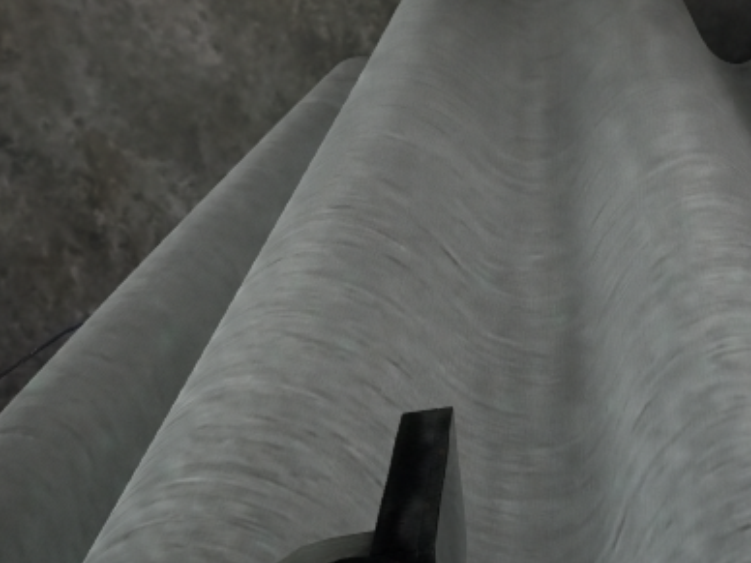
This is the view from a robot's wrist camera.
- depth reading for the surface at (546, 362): 55cm.
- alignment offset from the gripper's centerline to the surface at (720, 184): Right 8cm and down 7cm.
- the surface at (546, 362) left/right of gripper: Left.
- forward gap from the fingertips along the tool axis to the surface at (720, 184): 40cm.
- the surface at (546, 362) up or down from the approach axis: Down.
